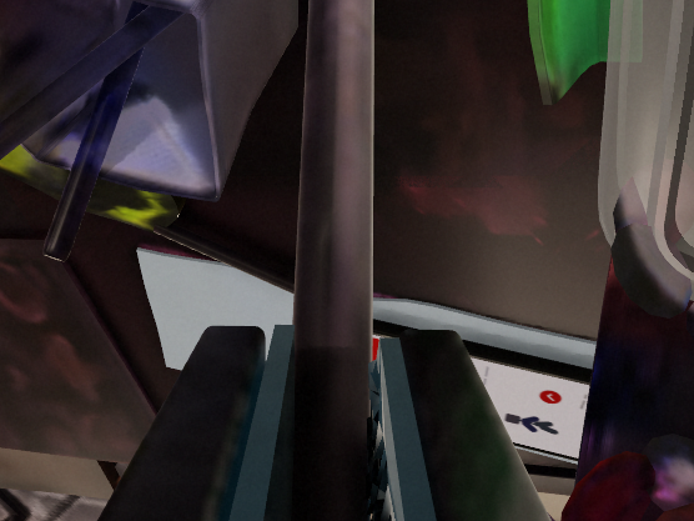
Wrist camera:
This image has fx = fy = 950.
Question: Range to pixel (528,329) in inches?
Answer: 18.1 in

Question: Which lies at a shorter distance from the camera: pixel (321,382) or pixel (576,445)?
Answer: pixel (321,382)

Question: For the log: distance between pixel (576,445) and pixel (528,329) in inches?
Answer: 3.4 in

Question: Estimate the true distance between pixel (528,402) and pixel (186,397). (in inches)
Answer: 17.0 in

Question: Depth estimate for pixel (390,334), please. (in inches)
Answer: 18.9 in

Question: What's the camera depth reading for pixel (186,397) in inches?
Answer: 2.9 in

